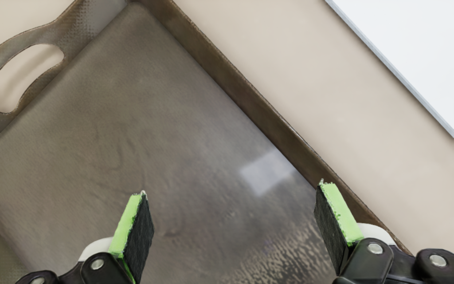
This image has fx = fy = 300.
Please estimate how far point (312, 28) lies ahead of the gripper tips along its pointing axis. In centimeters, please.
14.0 centimetres
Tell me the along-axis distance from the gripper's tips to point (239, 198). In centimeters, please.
7.1 centimetres
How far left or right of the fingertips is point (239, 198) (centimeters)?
right 0.8 centimetres
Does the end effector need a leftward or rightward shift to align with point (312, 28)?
right
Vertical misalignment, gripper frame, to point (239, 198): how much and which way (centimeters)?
down 6.4 centimetres
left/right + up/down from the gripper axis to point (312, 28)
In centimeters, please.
right 7.2 centimetres, then up 6.5 centimetres
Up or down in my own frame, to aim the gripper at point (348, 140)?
down
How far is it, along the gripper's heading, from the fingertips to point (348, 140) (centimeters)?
8.8 centimetres
